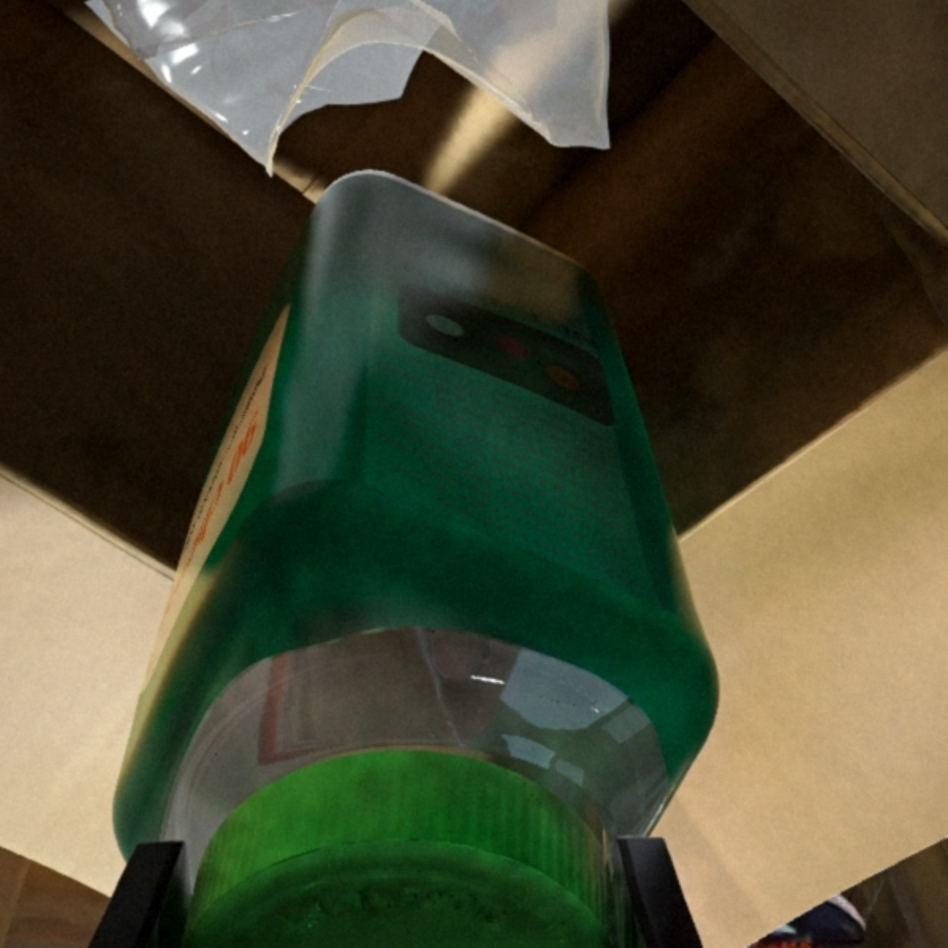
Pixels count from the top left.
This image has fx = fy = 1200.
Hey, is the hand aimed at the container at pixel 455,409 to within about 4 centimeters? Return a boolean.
False
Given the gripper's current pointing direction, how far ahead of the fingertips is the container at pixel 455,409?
45 millimeters.
